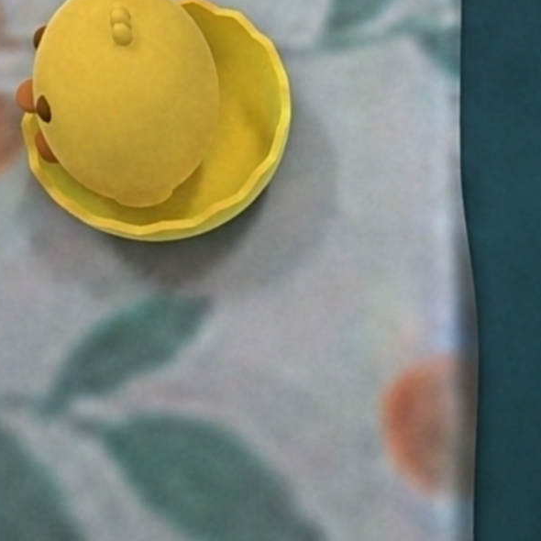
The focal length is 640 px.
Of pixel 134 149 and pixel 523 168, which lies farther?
pixel 523 168

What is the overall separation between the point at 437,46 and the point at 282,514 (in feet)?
0.315

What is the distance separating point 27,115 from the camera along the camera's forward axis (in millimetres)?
115

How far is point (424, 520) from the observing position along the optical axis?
106 millimetres

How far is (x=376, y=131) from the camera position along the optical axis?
12.6 centimetres

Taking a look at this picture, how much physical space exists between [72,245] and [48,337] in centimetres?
1.8

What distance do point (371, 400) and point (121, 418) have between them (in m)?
0.044

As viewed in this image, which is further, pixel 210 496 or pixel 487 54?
pixel 487 54

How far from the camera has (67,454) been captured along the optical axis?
4.54 inches

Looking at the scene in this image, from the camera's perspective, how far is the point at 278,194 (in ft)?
0.408

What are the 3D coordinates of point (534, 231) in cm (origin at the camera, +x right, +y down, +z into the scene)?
(5.1, -0.8, 12.0)

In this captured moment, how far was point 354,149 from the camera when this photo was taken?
125mm

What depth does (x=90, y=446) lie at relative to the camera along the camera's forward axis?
4.54 inches

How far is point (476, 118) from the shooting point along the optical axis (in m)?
0.127

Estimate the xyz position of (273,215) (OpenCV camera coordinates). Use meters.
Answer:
(0.001, -0.011, 0.123)

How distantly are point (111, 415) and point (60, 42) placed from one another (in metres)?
0.063
